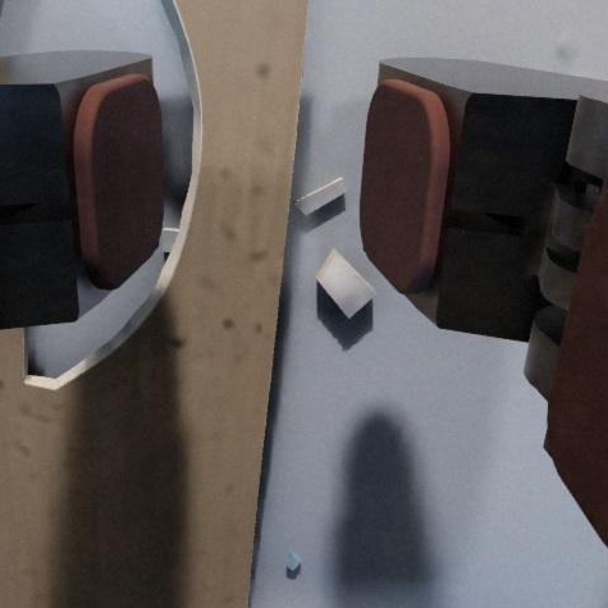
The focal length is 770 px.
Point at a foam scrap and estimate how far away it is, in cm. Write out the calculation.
Position in the image: (318, 195)
Endpoints: (299, 208), (344, 184)
Apparent size = sqrt((344 - 299)**2 + (208 - 184)**2) = 51 px
Real size ~ 1.2 cm
Distance from the camera = focal length * real size / apparent size = 770 * 1.2 / 51 = 18.1 cm
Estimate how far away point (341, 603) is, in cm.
23.6
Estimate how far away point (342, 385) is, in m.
0.210
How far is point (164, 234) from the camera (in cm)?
18.9
